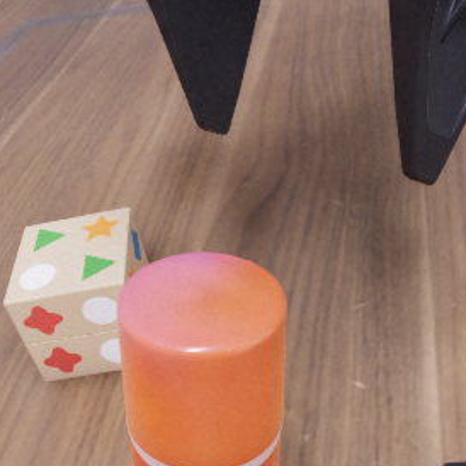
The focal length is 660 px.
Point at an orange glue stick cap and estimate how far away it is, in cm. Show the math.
Pixel: (210, 363)
Edges: (120, 363), (283, 363)
Span in the image = 283 - 120 = 163 px
Physical span ≈ 2.5 cm
Depth = focal length × physical span / span in the image = 660 × 2.5 / 163 = 10.1 cm
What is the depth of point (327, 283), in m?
0.294
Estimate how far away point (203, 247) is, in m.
0.333
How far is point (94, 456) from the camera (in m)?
0.249
